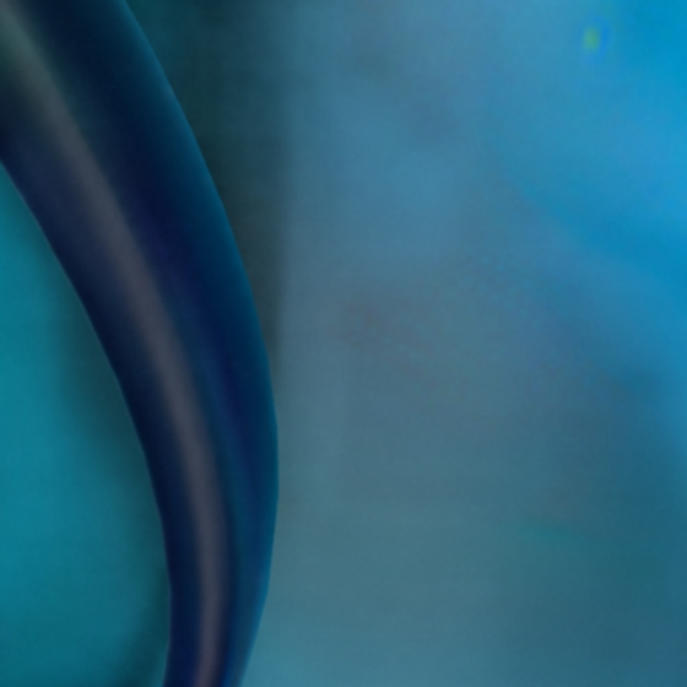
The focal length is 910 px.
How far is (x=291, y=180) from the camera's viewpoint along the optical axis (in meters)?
0.140

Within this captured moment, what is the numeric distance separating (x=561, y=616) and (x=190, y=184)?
0.347 feet

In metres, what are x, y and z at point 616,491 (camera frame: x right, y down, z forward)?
(0.046, 0.025, 0.155)

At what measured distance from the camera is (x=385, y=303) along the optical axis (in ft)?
0.478

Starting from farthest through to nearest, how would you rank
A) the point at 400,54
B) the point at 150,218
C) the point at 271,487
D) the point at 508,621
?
the point at 508,621
the point at 400,54
the point at 271,487
the point at 150,218

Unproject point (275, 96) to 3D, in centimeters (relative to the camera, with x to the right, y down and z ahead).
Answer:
(-1.0, -3.7, 13.7)

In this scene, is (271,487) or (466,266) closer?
(271,487)

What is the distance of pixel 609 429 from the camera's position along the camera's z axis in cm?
15.2

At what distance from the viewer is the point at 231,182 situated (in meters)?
0.140

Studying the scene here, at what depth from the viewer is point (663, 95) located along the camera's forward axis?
0.137 metres

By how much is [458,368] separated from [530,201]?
0.029m

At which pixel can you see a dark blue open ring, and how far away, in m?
(112,126), 0.087 m

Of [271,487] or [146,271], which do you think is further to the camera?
[271,487]

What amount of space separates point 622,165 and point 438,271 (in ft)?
0.107

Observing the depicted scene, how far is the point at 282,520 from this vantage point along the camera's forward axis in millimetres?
156

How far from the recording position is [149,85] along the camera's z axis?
0.096 metres

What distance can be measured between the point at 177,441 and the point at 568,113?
0.263 ft

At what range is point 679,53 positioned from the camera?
0.136m
